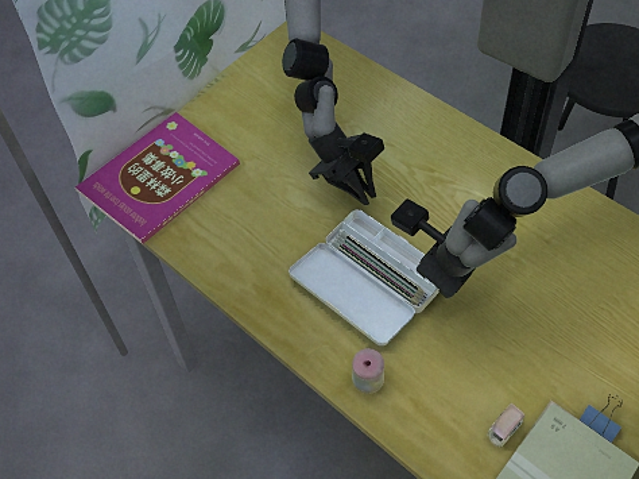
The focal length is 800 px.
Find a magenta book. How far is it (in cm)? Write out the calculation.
Position in the image: (154, 189)
Opposite edges: (108, 216), (206, 135)
Span in pixels = √((206 − 108)² + (216 − 135)²) = 127 px
Real span ≈ 23.9 cm
Distance from the camera = focal length × real span / span in pixels = 800 × 23.9 / 127 = 150.6 cm
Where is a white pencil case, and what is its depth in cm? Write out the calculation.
Position in the image: (324, 266)
Opposite edges: (326, 241), (418, 312)
Span in pixels = √((418 − 326)² + (312 − 241)²) = 116 px
Real span ≈ 20.3 cm
Distance from the camera = focal length × real span / span in pixels = 800 × 20.3 / 116 = 140.0 cm
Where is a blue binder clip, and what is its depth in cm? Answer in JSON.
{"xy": [593, 421], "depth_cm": 116.2}
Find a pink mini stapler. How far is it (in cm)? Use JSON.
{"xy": [496, 439], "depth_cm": 115.3}
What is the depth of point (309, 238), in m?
1.39
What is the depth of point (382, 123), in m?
1.55
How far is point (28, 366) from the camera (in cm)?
205.3
